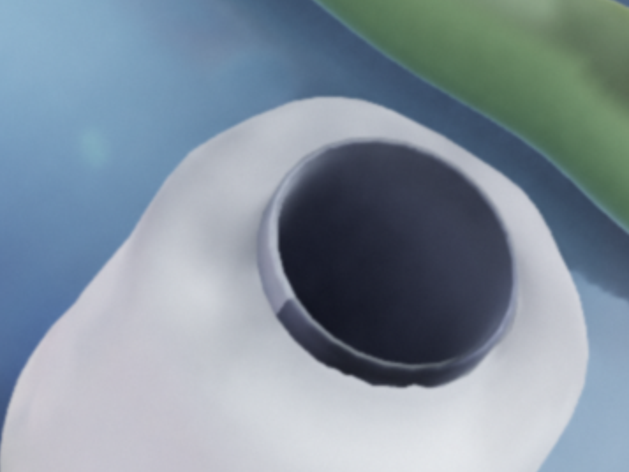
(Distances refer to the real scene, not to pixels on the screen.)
The distance separating pixel 127,261 and pixel 69,323 is roughly 27 mm.
The estimated depth of pixel 587,30 from the camera is 503 mm.
Pixel 559,46 is farther from the camera than pixel 69,323 by 67 mm.
From the lens, pixel 335,300 is about 445 mm away.
The camera is separated from pixel 421,162 by 410 mm.
As the crow flies, pixel 587,30 to pixel 559,46 is 6 mm.
Pixel 127,261 is at a depth of 411 mm.
